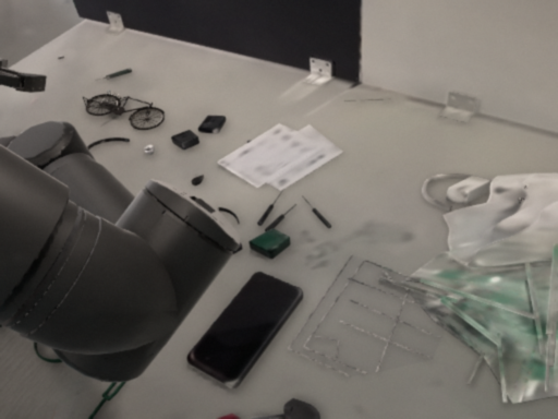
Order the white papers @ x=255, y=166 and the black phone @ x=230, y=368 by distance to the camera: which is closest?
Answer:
The black phone
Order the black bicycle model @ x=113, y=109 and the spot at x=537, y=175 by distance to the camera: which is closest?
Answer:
The spot at x=537, y=175
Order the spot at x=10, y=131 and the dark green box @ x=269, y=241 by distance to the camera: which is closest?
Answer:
The dark green box @ x=269, y=241
